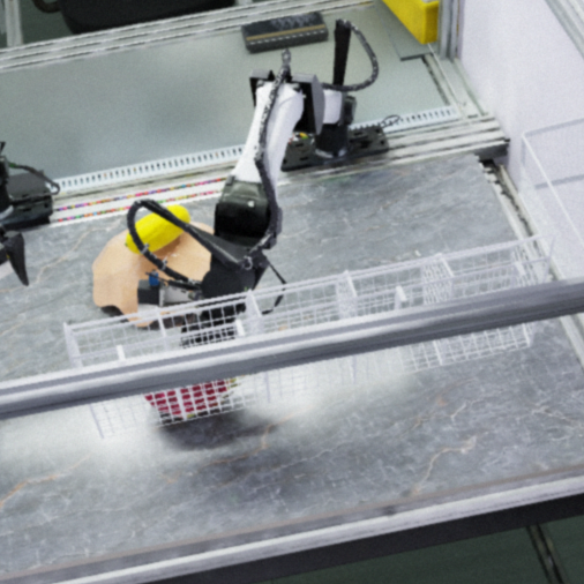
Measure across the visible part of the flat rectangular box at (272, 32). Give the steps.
True span: about 16.9 cm
Endpoints: (243, 37), (325, 24)
Apparent span = sqrt((325 - 243)^2 + (37 - 24)^2) = 83 px
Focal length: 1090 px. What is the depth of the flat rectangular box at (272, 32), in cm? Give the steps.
Distance = focal length * true span / apparent span = 1090 * 16.9 / 83 = 221.9 cm
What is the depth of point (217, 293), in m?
1.423
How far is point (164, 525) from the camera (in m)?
1.506
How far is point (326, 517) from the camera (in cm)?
150.8
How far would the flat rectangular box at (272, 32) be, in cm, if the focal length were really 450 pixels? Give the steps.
Distance = focal length * true span / apparent span = 450 * 16.9 / 83 = 91.6 cm
